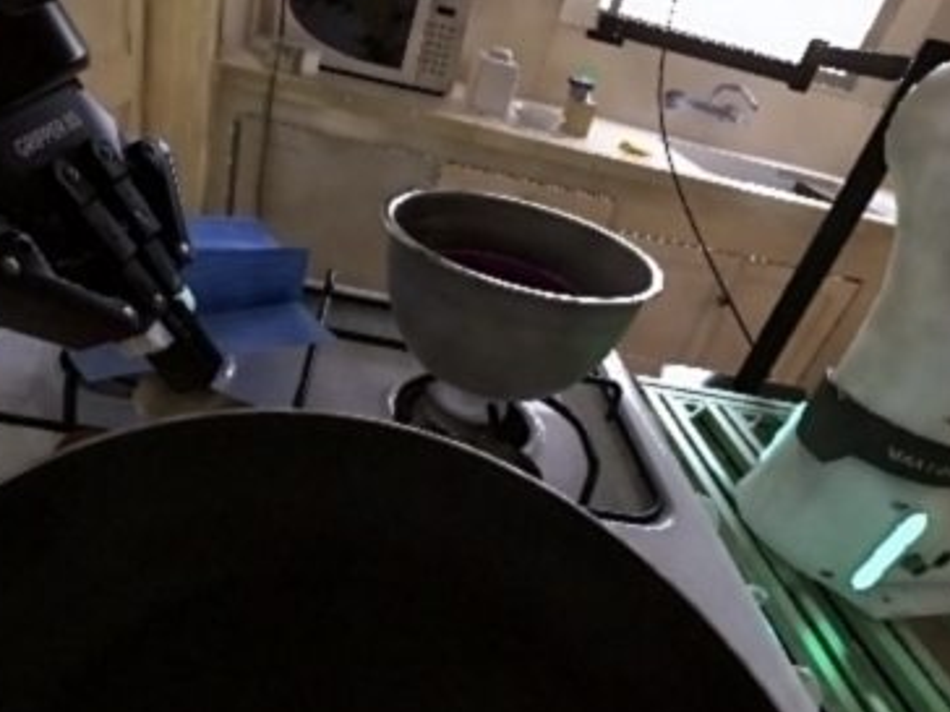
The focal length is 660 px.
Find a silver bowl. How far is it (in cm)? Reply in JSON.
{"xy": [536, 361], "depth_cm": 36.5}
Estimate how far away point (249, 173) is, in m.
1.602
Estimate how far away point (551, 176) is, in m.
1.653
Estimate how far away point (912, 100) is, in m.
0.489
